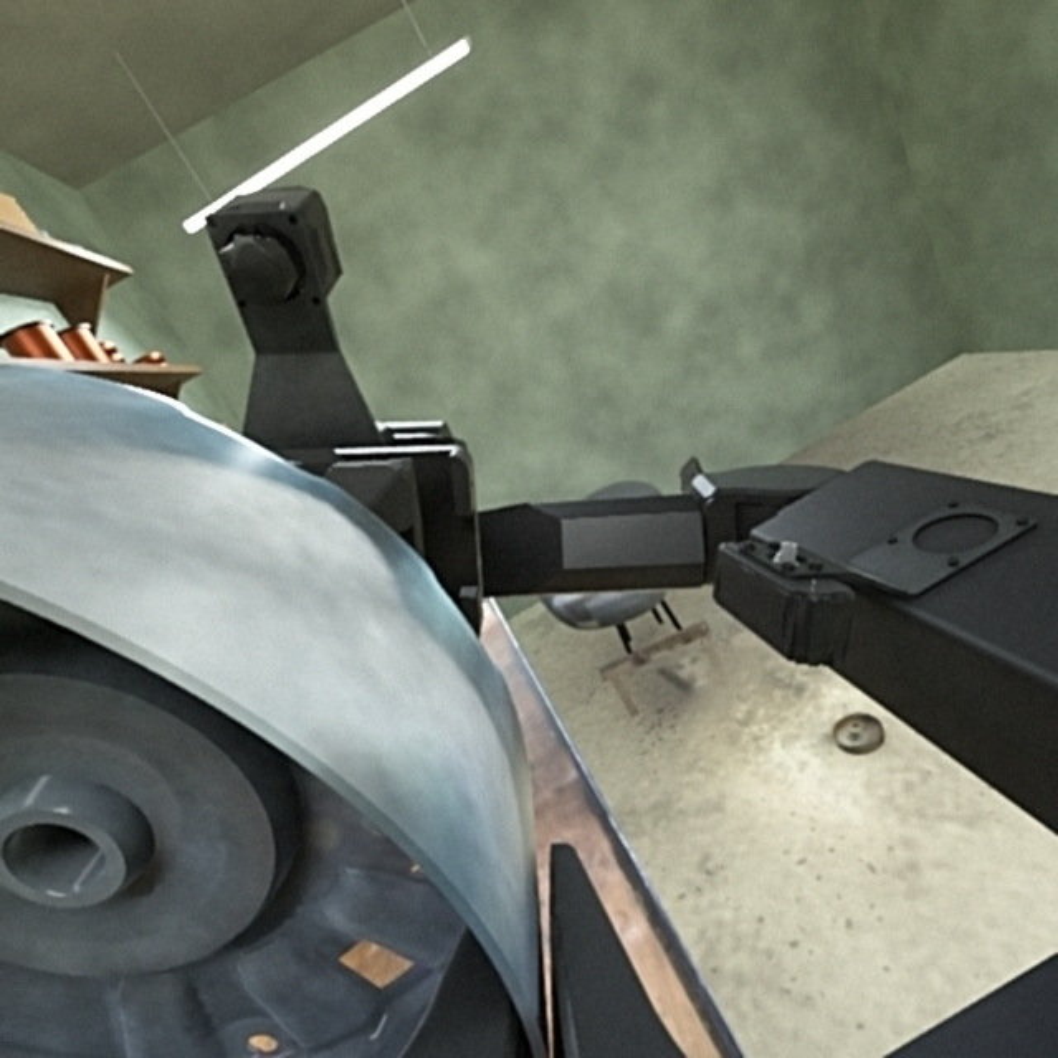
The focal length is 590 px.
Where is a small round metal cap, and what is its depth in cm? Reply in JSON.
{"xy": [862, 734], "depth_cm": 164.0}
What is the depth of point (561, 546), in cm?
51.4
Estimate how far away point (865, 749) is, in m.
1.616
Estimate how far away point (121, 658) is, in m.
0.082
